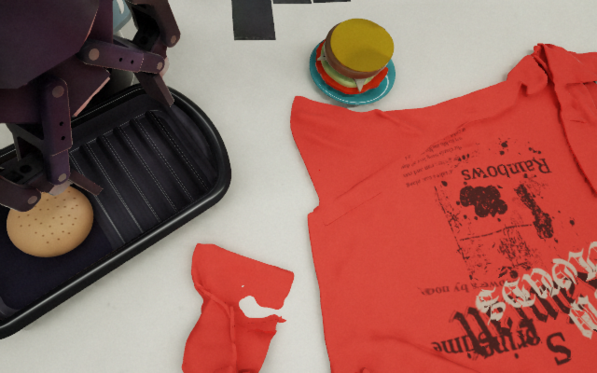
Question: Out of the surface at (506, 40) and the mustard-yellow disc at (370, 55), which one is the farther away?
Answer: The farther one is the surface at (506, 40).

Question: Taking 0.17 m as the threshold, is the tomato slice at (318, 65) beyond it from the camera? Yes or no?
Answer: yes

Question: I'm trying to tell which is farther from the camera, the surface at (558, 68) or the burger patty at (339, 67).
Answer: It's the surface at (558, 68).

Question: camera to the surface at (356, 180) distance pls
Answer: It's 0.361 m away.

